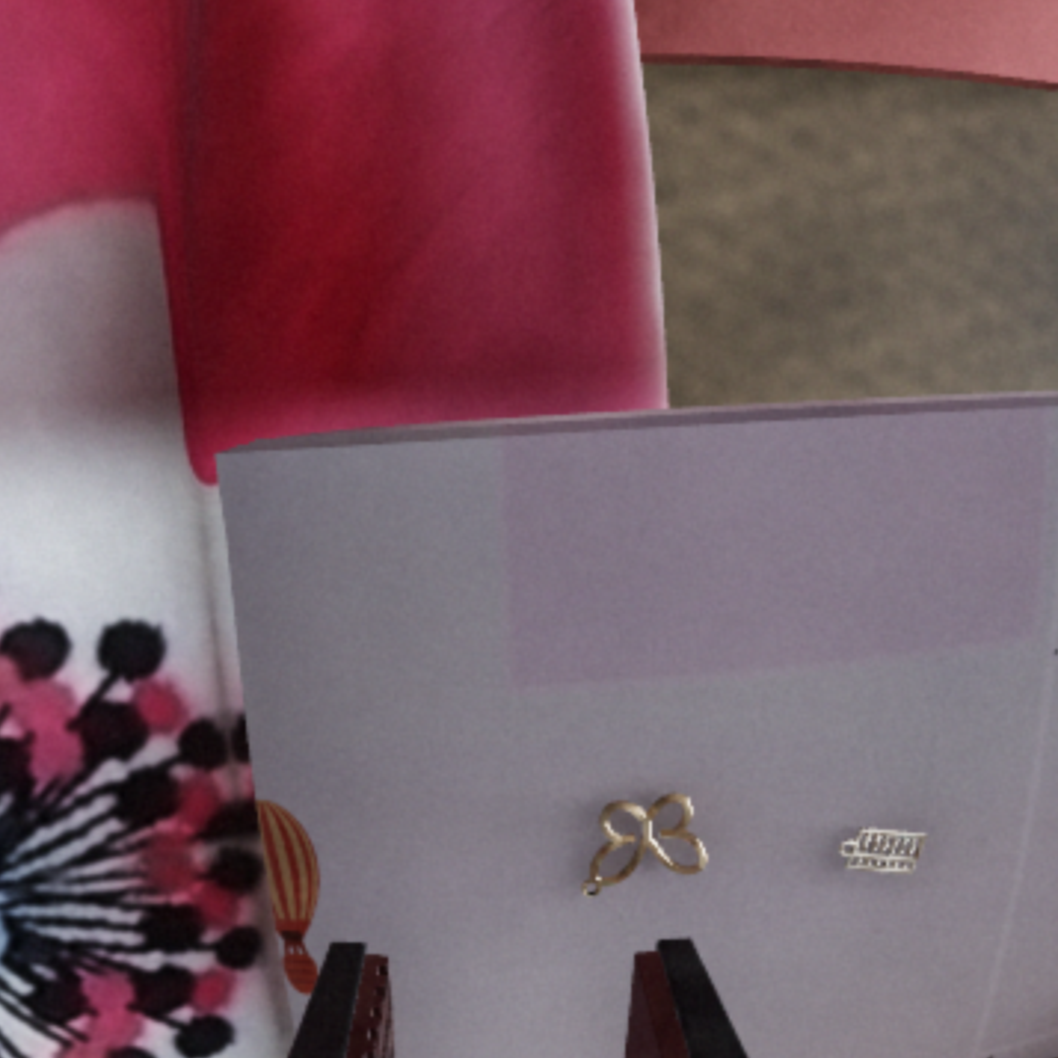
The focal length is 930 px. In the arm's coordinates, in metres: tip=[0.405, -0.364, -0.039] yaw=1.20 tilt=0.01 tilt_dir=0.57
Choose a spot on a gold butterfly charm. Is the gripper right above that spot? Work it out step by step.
Gold butterfly charm: at (638, 854)
Spot straight below the gripper: (502, 852)
Offset right in the image: about 0.024 m
Offset up in the image: about 0.000 m
Image right, in the arm's axes = (cos(yaw), sin(yaw)) = (cos(1.20), sin(1.20)) = (0.362, 0.932)
Image up, in the arm's axes = (-sin(yaw), cos(yaw)) = (-0.932, 0.362)
Move = offset right * image right + offset up * image up = 0.024 * (0.362, 0.932) + 0.000 * (-0.932, 0.362) = (0.009, 0.022) m
Goal = tip + move = (0.405, -0.364) + (0.009, 0.022) = (0.414, -0.342) m
Length of the move = sqrt(0.009^2 + 0.022^2) = 0.024 m
Lined up (within 0.02 m)? 0.024 >= 0.02, so no
